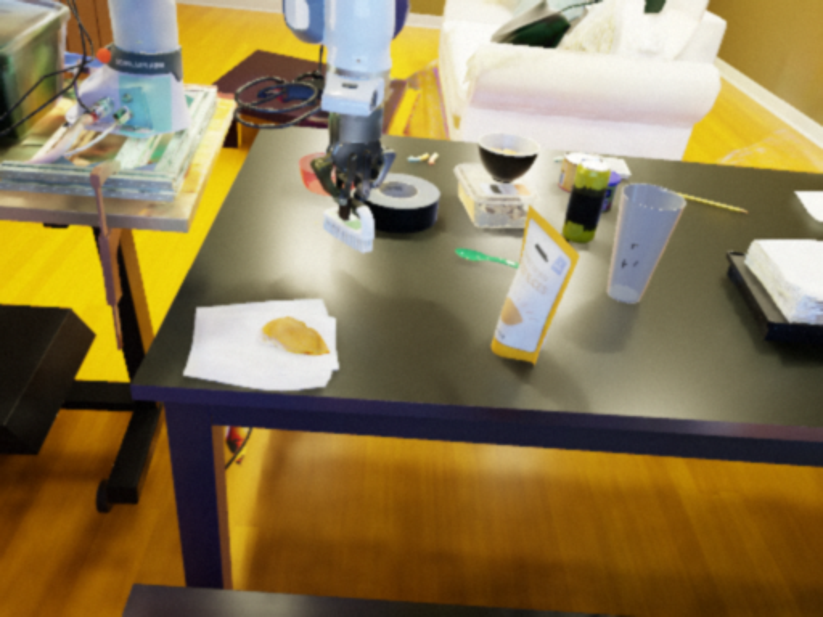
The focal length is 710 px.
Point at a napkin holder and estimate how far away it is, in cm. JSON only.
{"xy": [775, 325], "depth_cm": 104.6}
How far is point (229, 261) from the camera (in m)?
1.122
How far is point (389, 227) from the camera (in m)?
1.248
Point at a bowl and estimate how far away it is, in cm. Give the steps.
Location: (511, 163)
Edge pixels: (481, 158), (536, 158)
Apparent size = 536 - 481 = 55 px
Real size ~ 10.0 cm
Depth = focal length * real size / apparent size = 710 * 10.0 / 55 = 129.1 cm
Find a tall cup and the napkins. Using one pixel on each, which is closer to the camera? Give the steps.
Tall cup: at (656, 204), depth ~ 110.2 cm
Napkins: at (230, 354), depth ~ 91.8 cm
Depths: 91.8 < 110.2
Answer: napkins
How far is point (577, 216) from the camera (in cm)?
125.6
